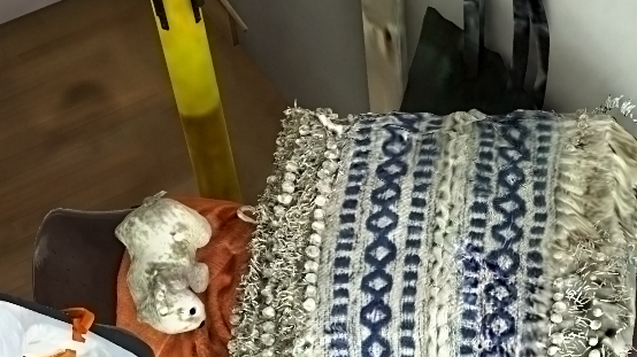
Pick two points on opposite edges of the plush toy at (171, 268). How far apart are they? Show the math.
Actual span: about 17.2 cm
Opposite edges: (154, 195), (187, 330)
Span in the image = sqrt((187 - 154)^2 + (330 - 195)^2) = 139 px
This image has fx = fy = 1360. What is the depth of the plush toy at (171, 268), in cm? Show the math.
Depth = focal length * actual span / span in the image = 1360 * 17.2 / 139 = 168.3 cm
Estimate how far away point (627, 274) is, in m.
1.631
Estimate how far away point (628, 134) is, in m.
1.768
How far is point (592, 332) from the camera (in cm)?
156.2
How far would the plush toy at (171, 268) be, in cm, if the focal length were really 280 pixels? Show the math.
Depth = focal length * actual span / span in the image = 280 * 17.2 / 139 = 34.6 cm
